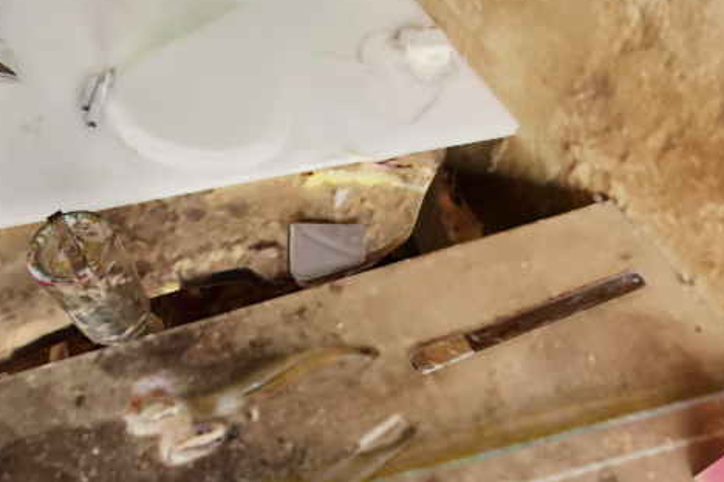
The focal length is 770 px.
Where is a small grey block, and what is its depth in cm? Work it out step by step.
Position in the image: (310, 260)
Edges: (288, 251), (365, 251)
Span in pixels = 365 − 288 = 77 px
Actual span ≈ 8.7 cm
Depth = focal length × actual span / span in pixels = 770 × 8.7 / 77 = 87.0 cm
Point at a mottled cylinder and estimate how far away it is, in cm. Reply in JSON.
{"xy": [64, 246], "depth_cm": 65.5}
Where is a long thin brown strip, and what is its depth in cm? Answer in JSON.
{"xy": [449, 356], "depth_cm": 76.9}
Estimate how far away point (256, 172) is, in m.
0.888
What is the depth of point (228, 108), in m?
0.943
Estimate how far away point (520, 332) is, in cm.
79.5
